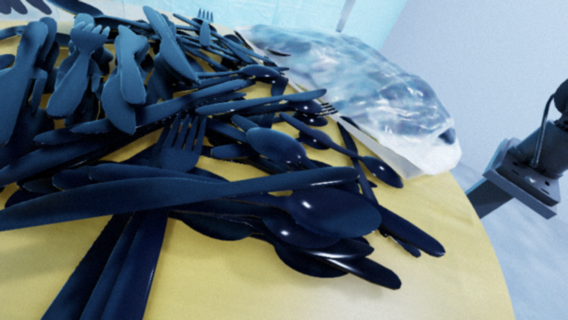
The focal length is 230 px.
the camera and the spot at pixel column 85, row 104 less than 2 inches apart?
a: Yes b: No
b
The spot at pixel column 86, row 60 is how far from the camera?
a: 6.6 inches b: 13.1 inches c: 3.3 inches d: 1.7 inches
a
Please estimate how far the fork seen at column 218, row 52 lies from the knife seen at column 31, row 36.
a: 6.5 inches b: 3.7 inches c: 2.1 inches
a
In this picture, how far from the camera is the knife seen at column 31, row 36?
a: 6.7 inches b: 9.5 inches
a
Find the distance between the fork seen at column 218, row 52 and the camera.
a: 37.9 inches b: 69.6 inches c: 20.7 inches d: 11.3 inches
d
